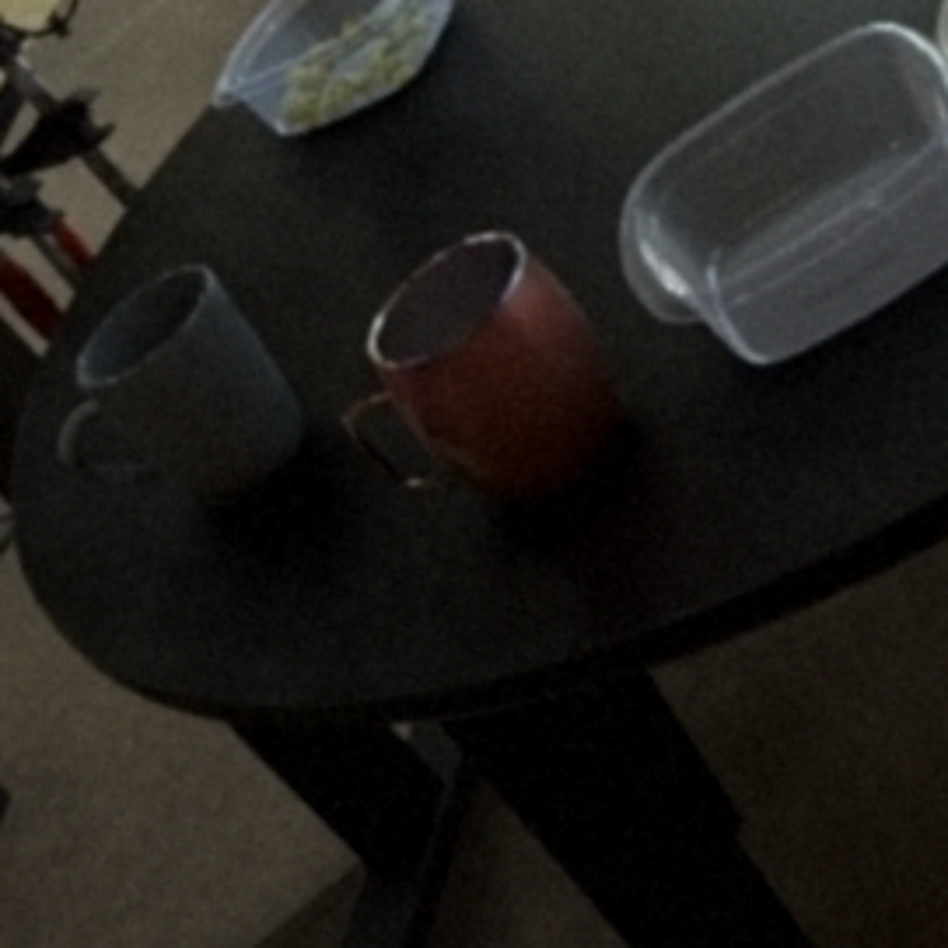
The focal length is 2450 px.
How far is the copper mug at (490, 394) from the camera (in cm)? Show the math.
Actual span ≈ 12.6 cm
Edges: (392, 295), (578, 482)
Apparent span = √((578 - 392)² + (482 - 295)²) = 264 px
Distance from the camera = focal length · actual span / apparent span = 2450 · 12.6 / 264 = 116.9 cm
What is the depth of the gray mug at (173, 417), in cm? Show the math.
Actual span ≈ 12.1 cm
Edges: (104, 321), (234, 503)
Apparent span = √((234 - 104)² + (503 - 321)²) = 224 px
Distance from the camera = focal length · actual span / apparent span = 2450 · 12.1 / 224 = 132.3 cm
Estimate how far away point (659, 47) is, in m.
1.451
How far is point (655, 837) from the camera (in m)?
1.178
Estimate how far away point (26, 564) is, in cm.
139.3
